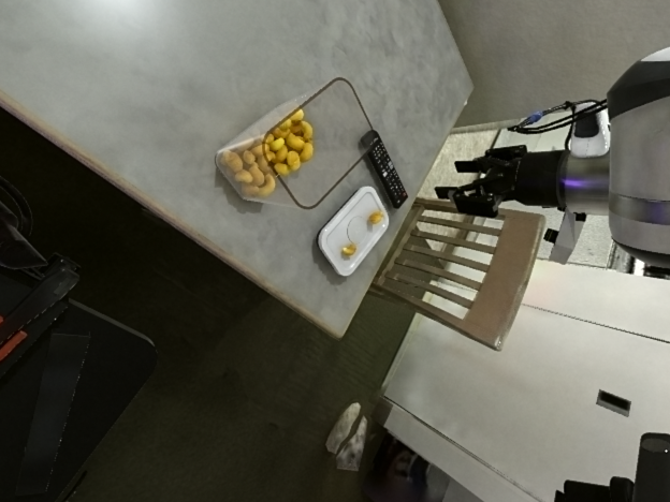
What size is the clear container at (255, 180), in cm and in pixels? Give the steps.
Real span ~ 20.4 cm
Edges: (241, 197), (362, 106)
Span in pixels = sqrt((362 - 241)**2 + (197 - 106)**2) = 151 px
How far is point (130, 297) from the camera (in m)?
1.050
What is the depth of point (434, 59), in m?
0.761
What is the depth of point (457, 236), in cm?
235.8
